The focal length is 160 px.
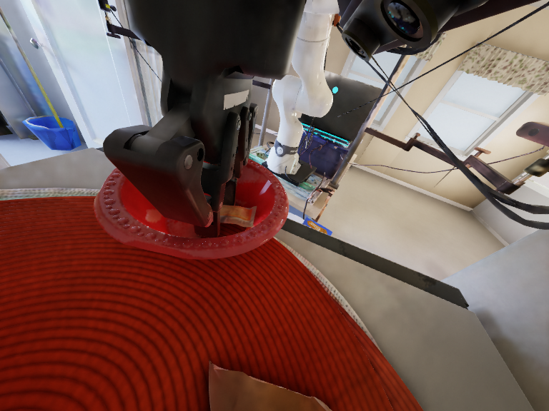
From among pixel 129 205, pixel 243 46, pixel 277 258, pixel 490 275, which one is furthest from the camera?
pixel 490 275

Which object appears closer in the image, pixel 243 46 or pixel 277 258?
pixel 243 46

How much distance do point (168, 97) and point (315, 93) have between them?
66.9 centimetres

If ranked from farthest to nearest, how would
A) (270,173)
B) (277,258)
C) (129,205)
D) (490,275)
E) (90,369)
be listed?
(490,275), (270,173), (277,258), (129,205), (90,369)

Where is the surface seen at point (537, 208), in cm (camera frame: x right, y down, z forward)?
(15.0, 0.2, 9.4)

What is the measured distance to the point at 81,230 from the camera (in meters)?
0.138

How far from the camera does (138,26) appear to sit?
63 mm

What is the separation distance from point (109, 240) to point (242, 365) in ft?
0.461

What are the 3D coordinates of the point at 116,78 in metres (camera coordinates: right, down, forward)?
(-1.061, -0.855, 1.104)

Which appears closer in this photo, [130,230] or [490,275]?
[130,230]

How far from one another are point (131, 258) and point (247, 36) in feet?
0.533

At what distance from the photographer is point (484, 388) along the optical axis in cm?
13.6

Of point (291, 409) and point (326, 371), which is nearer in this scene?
point (291, 409)

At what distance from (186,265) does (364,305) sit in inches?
6.76

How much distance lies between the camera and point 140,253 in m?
0.134

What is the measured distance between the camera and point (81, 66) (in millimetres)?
1124

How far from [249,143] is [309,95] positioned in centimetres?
57.5

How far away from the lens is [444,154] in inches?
22.70

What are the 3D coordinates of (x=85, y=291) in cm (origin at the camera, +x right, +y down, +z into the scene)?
(-12.4, 5.7, 10.8)

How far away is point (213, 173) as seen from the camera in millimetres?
107

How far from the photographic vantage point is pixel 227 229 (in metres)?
0.172

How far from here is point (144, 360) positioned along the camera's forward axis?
0.092m

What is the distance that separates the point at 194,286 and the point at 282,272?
7.3cm
